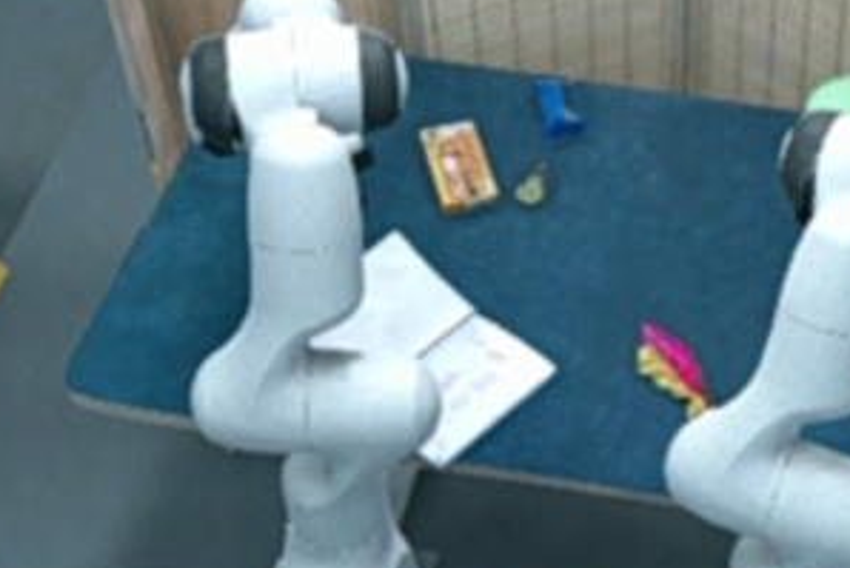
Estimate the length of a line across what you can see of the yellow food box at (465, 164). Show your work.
Actual size ≈ 7.8 cm
Edge pixels: (431, 176), (484, 159)
Size in the image = sqrt((484 - 431)^2 + (176 - 159)^2) = 56 px
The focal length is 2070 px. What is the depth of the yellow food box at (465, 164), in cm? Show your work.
Distance = focal length * actual size / size in the image = 2070 * 7.8 / 56 = 288.3 cm
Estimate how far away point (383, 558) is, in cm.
231.4
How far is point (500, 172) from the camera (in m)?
2.857
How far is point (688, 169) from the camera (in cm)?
286.5
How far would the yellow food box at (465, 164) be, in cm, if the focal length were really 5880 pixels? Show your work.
Distance = focal length * actual size / size in the image = 5880 * 7.8 / 56 = 819.0 cm
